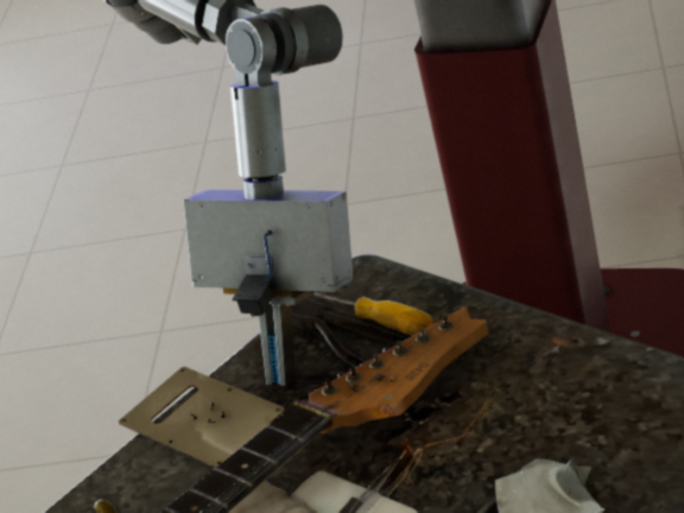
The guitar located at (327, 410) appears at a camera distance of 1.4 m.
In the real scene, the guitar located at (327, 410) and the yellow screwdriver located at (365, 308) are separated by 0.2 m, point to point.
The spot at pixel (619, 445) lies at roughly 1.4 m from the camera.
From where the picture was taken, the yellow screwdriver located at (365, 308) is about 1.6 m away.
Comparing the beige cover plate located at (220, 436) with the spot at pixel (502, 283), the object at greater depth is the spot at pixel (502, 283).
